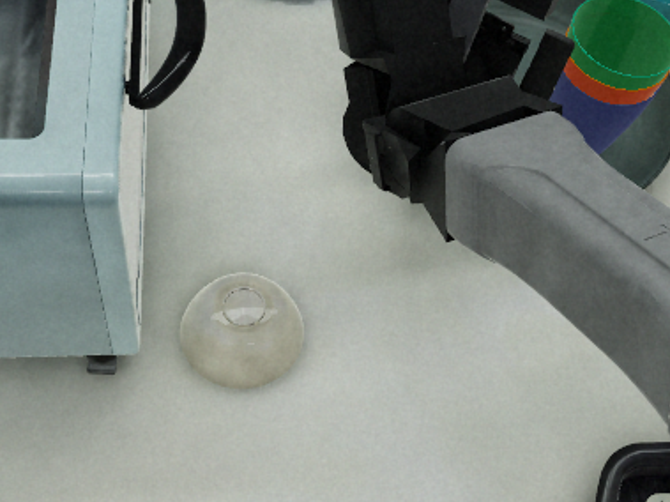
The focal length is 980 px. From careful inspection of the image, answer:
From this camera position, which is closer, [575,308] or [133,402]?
[575,308]

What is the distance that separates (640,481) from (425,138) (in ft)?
0.971

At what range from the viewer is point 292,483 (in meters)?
0.605

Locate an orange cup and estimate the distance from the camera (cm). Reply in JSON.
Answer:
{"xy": [607, 91], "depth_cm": 67.6}

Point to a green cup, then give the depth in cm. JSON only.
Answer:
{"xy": [635, 41], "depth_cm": 72.2}

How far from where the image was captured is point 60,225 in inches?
19.03

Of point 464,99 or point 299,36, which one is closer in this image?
point 464,99

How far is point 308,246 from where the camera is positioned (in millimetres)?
698

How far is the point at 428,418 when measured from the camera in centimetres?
63.7

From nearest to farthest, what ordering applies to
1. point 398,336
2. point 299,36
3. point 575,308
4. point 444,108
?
point 575,308, point 444,108, point 398,336, point 299,36

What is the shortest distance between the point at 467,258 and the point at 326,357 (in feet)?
0.436

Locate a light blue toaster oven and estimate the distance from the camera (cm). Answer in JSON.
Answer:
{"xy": [52, 289], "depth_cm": 53.5}

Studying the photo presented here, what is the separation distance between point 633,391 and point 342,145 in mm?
279

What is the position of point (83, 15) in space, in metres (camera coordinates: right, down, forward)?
(-0.134, -0.126, 0.523)

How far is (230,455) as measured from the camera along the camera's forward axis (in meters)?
0.610

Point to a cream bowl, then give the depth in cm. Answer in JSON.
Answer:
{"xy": [251, 315], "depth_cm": 62.3}

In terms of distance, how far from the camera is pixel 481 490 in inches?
24.21

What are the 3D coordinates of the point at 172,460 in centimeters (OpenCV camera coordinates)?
(-10.1, 13.0, 60.5)

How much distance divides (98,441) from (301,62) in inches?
13.71

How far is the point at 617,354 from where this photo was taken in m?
0.388

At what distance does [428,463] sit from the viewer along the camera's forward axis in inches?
24.43
